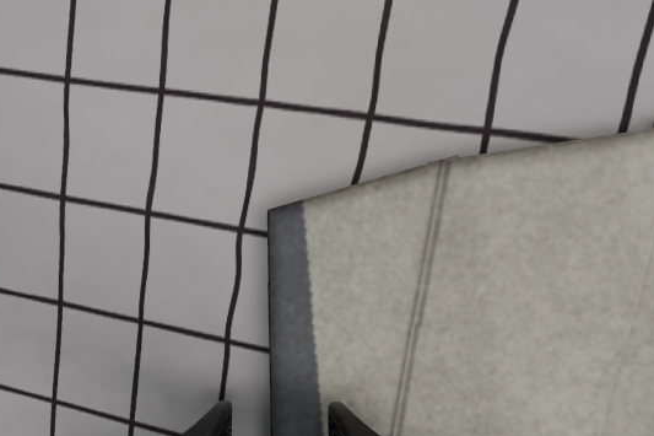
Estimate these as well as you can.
[request] How far away is the spot at (x=69, y=383) from the hand's fingertips?
1) 0.048 m 2) 0.104 m
[reply] 2
[request] Left or right of the gripper: the spot at (x=355, y=344)?
1) right 2) left
[reply] 1
[request] In its own camera frame, must the tool tip rise or drop to point straight at the spot at (x=355, y=344)?
1) up 2) down
[reply] 1
